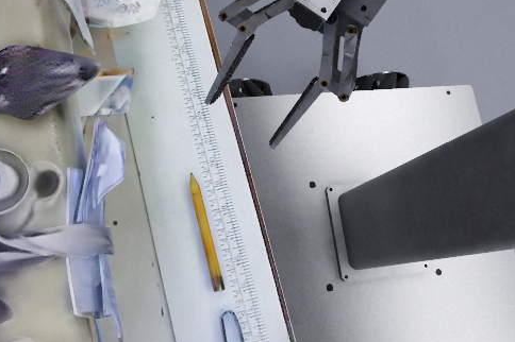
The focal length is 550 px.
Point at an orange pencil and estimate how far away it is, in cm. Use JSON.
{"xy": [216, 273], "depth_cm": 52.5}
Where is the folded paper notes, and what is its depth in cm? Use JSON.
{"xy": [102, 178], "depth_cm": 32.6}
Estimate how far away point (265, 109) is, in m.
1.068
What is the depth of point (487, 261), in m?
1.068
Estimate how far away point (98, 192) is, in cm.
32.0
